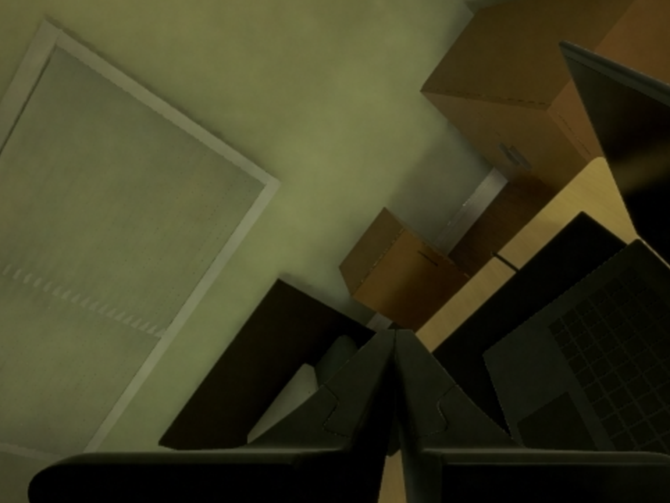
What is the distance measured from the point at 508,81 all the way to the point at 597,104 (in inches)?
49.35

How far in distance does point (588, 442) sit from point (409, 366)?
36.7 centimetres

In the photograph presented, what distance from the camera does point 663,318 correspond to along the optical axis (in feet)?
1.123

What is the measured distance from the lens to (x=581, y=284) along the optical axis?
17.45 inches

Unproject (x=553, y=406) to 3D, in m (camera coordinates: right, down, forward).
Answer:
(0.228, 0.161, 0.388)

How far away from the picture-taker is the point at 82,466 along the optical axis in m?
0.046

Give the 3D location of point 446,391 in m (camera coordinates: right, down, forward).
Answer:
(0.022, 0.027, 0.075)

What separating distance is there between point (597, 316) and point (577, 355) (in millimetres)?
47

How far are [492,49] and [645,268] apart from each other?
1.537 metres

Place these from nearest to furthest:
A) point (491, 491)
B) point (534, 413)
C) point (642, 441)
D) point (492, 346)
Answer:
1. point (491, 491)
2. point (642, 441)
3. point (534, 413)
4. point (492, 346)

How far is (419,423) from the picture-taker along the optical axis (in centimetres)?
6.6

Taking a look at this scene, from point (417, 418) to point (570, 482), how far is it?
32mm

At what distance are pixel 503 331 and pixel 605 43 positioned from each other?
1.008 metres

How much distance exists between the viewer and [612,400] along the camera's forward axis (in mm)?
341

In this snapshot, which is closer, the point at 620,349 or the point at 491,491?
the point at 491,491

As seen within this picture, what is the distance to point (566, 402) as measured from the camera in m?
0.379

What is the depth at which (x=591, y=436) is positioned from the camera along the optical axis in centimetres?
34.0

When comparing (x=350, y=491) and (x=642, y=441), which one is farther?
(x=642, y=441)

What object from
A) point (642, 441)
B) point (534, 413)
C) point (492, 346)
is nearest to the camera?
point (642, 441)

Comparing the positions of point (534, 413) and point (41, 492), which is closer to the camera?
point (41, 492)

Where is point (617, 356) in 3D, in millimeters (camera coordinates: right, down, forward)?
(277, 102, 360)

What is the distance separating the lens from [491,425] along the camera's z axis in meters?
0.063

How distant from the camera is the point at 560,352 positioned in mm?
417
